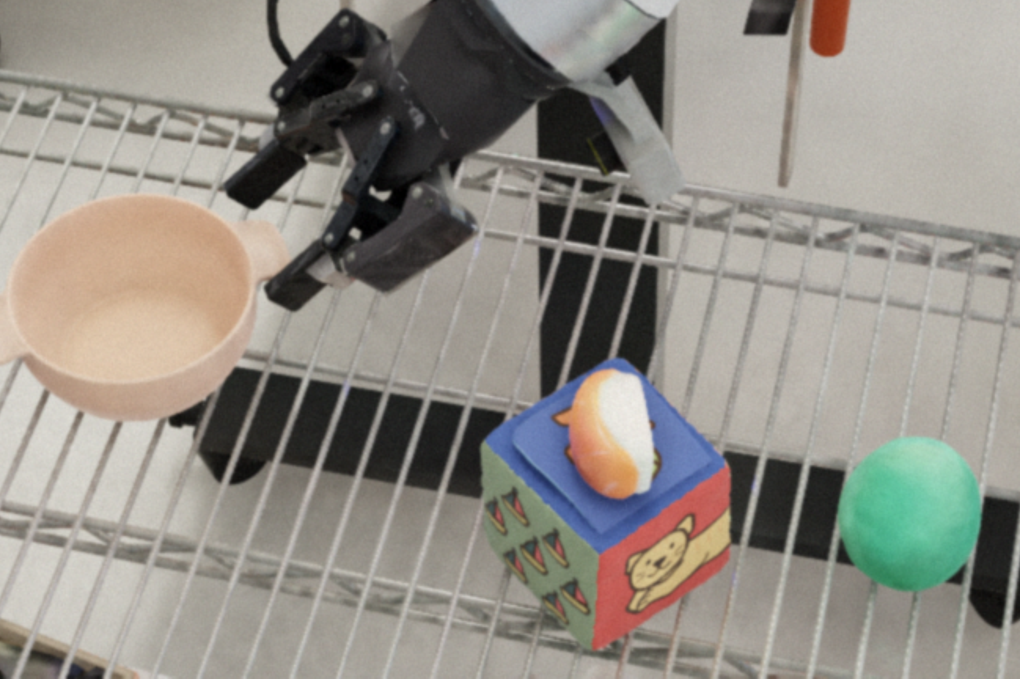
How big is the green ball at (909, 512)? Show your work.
True size ≈ 6.7 cm
Edges: (909, 436), (909, 590)
Apparent size = 590 - 436 = 154 px
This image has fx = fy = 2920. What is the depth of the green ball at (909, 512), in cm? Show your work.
Depth = focal length * true size / apparent size = 2920 * 6.7 / 154 = 127.0 cm
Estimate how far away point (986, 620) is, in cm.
213.6
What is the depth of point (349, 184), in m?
1.353
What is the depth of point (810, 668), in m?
1.282
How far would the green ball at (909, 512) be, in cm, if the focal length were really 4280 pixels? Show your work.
Depth = focal length * true size / apparent size = 4280 * 6.7 / 154 = 186.2 cm
